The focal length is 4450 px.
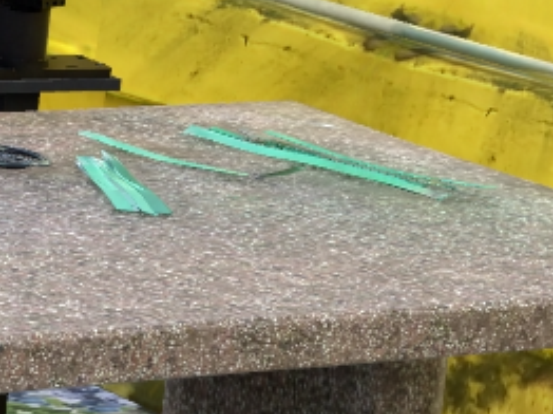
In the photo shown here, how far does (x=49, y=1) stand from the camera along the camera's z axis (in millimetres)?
4417

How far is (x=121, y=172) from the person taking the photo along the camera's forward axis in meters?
4.099

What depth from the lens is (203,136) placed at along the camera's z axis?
432.2 cm

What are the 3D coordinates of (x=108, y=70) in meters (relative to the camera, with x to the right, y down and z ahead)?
(-0.169, -0.137, 4.488)

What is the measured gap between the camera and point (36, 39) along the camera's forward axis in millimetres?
4432

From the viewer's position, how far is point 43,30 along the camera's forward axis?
14.554 feet

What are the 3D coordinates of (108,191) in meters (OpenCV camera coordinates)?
(-0.152, -0.014, 4.020)

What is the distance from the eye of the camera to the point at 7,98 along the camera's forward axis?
444.0cm

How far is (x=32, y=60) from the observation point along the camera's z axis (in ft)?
14.549

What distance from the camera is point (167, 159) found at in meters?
4.205

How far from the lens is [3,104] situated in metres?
4.441
